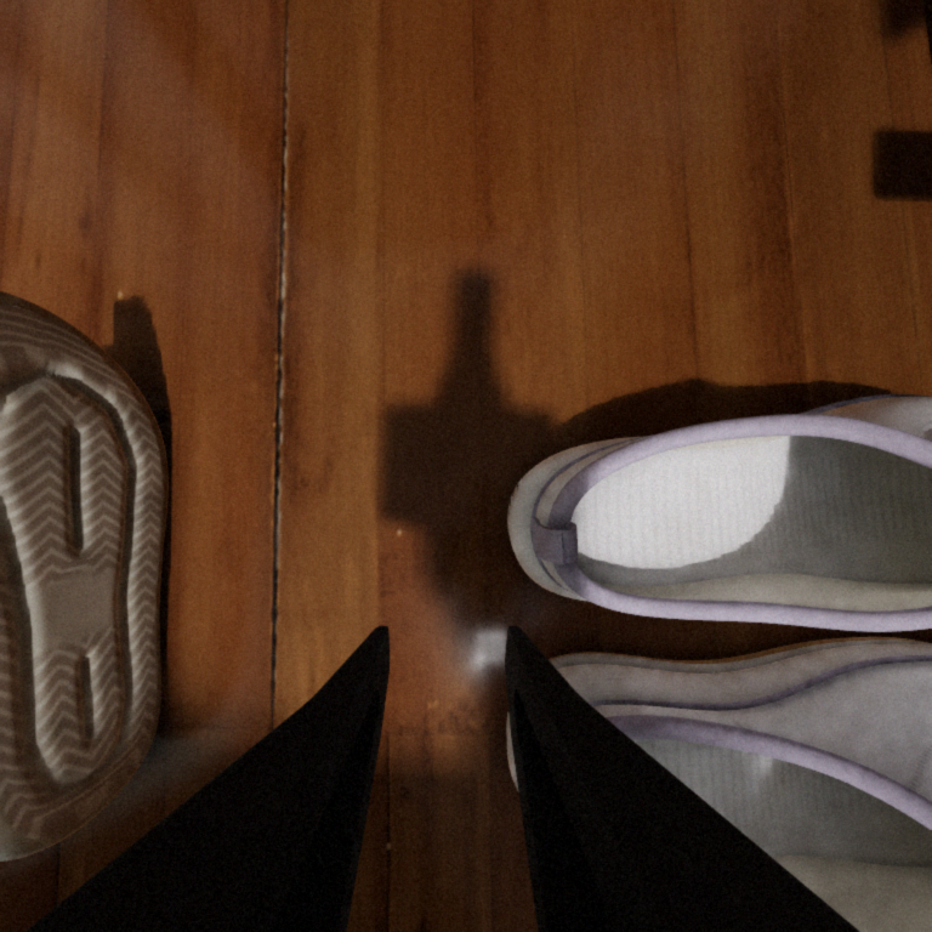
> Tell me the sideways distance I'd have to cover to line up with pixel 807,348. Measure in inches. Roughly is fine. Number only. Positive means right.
+9
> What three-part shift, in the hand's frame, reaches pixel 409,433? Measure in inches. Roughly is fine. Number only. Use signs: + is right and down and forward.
[-1, -1, +6]
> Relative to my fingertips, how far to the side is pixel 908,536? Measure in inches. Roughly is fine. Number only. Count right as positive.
+9
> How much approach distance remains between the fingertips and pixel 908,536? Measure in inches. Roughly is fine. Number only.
3
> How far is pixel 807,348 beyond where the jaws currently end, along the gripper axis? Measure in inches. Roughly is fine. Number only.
6
